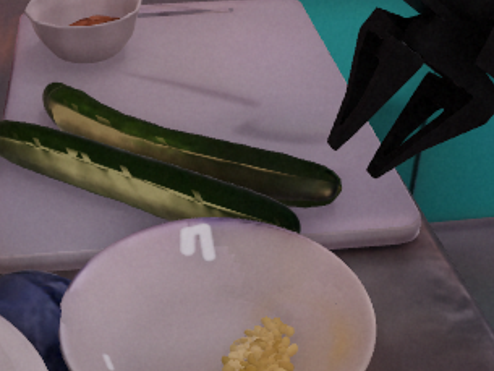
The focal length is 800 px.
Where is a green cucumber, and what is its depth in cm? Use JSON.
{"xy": [96, 177], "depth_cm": 60.3}
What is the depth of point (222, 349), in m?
0.498
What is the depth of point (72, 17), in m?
0.851
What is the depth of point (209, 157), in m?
0.608
